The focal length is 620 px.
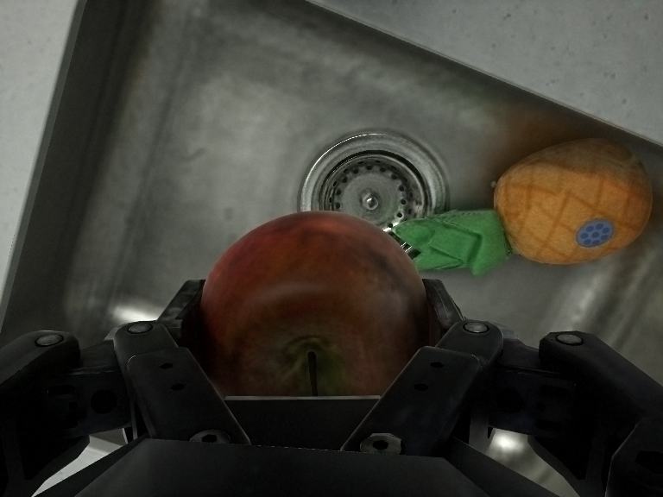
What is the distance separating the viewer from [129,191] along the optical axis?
0.461 m

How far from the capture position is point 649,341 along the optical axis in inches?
16.47

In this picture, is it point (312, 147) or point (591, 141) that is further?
point (312, 147)

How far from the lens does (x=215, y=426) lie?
0.305ft

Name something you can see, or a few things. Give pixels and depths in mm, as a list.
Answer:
- plush pineapple (582, 219): 394 mm

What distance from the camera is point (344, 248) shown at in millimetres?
155

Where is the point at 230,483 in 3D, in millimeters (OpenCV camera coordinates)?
(-8, 19, 51)

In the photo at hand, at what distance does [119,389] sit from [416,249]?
367mm

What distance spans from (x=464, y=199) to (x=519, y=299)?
0.307ft

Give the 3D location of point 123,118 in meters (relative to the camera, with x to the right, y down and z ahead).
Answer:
(-0.146, -0.091, 0.435)

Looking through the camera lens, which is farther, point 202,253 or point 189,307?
point 202,253

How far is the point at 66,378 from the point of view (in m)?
0.131

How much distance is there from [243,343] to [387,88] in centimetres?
33.0

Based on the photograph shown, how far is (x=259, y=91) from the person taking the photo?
17.53 inches

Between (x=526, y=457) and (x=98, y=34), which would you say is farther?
(x=526, y=457)

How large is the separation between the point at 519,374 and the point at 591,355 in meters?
0.015

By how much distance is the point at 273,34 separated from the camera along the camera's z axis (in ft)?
1.413

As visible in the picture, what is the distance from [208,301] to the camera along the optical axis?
160mm
